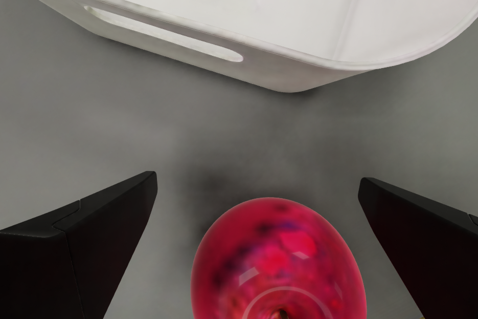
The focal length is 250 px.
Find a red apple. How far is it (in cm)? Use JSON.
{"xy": [298, 297], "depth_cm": 9.5}
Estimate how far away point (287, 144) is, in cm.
16.4
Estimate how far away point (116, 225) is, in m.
0.08
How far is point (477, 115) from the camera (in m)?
0.16
